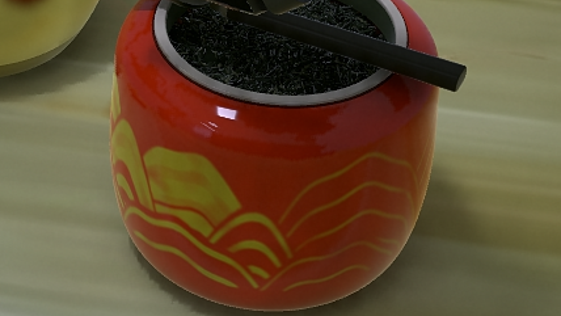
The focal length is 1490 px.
Q: Which of point (438, 43) or point (521, 298) is the shorter distance from the camera? Tell me briefly.
A: Point (521, 298), I think.
Q: Estimate depth: the black tea scoop near (408, 62). No need to be exact. Tell me briefly.
A: 0.53m from the camera.
Q: distance from camera to point (143, 307)? No need to be exact. Tell me briefly.
A: About 0.58m.
